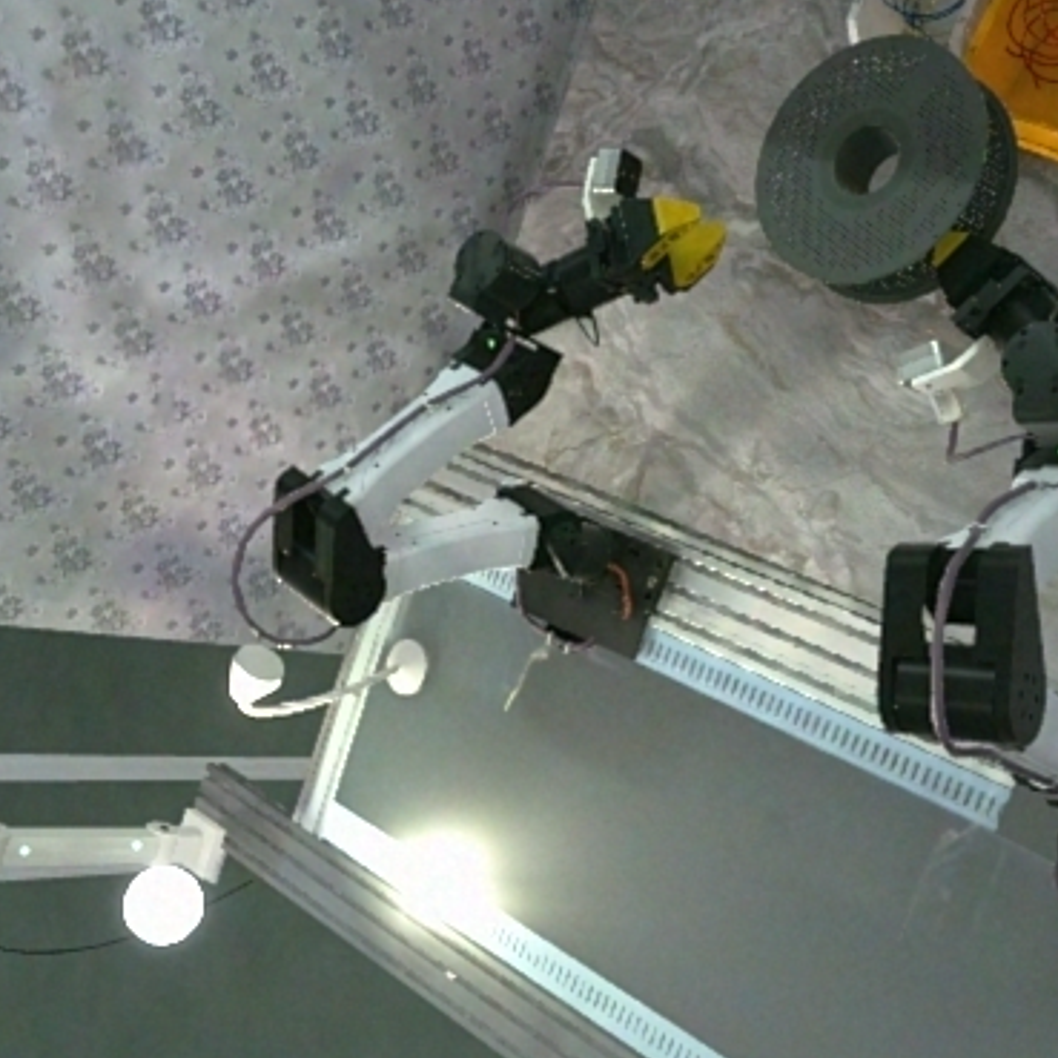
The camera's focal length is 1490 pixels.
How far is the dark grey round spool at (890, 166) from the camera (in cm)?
110.5
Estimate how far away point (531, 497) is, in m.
1.50
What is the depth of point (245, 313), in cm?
156.0
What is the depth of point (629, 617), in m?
1.58
